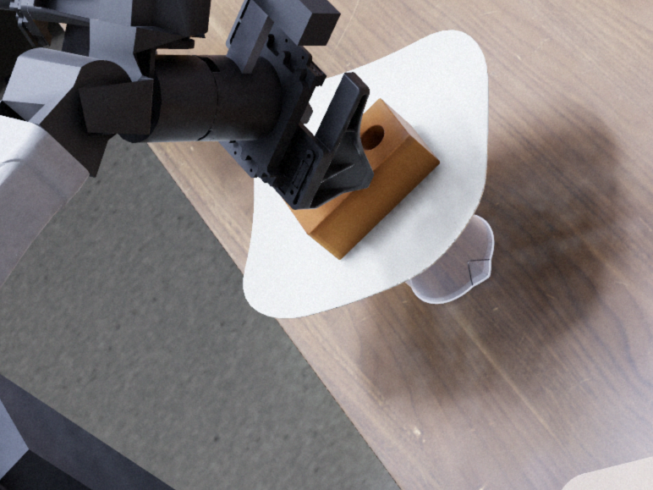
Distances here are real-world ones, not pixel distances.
dist pixel x=624, y=487 to pixel x=23, y=331 ... 7.0 ft
lens-to-pixel x=614, y=286 distance ... 5.8 ft
depth at pixel x=80, y=364 ... 11.5 ft
camera depth of pixel x=23, y=331 ... 11.9 ft
dist pixel x=80, y=364 to pixel x=540, y=23 ... 5.5 ft
camera range to pixel x=227, y=99 ... 5.3 ft
distance camera to pixel x=624, y=487 ... 5.2 ft
